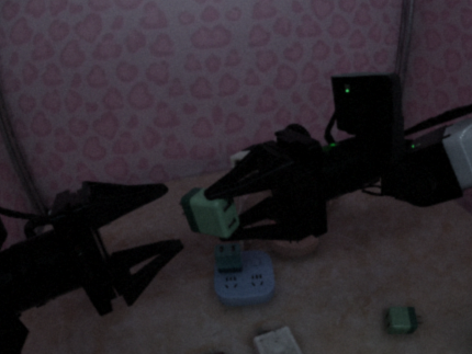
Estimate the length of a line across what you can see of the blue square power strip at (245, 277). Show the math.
Real size ≈ 9.8 cm
Edge pixels: (214, 280), (274, 275)
Size in the image = √((274 − 214)² + (280 − 275)²) = 60 px
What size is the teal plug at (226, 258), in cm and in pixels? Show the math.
Real size ≈ 4.1 cm
Edge pixels: (215, 259), (241, 257)
Size in the image = √((241 − 215)² + (259 − 257)²) = 26 px
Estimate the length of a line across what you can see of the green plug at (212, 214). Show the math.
Real size ≈ 6.0 cm
Edge pixels: (179, 203), (239, 223)
Size in the image = √((239 − 179)² + (223 − 203)²) = 63 px
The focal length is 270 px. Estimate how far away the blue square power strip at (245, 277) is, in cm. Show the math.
Depth = focal length × real size ÷ size in the image = 270 × 9.8 ÷ 60 = 44.1 cm
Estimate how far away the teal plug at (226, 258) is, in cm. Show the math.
Depth = focal length × real size ÷ size in the image = 270 × 4.1 ÷ 26 = 42.6 cm
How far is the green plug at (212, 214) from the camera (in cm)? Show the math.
Depth = focal length × real size ÷ size in the image = 270 × 6.0 ÷ 63 = 25.7 cm
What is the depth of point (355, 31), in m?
0.663
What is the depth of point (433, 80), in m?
0.675
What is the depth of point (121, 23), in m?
0.473
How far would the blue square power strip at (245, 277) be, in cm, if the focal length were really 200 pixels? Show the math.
Depth = focal length × real size ÷ size in the image = 200 × 9.8 ÷ 60 = 32.7 cm
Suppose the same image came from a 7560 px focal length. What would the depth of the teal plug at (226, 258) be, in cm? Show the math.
Depth = focal length × real size ÷ size in the image = 7560 × 4.1 ÷ 26 = 1192.2 cm
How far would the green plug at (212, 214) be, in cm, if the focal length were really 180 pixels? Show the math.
Depth = focal length × real size ÷ size in the image = 180 × 6.0 ÷ 63 = 17.1 cm
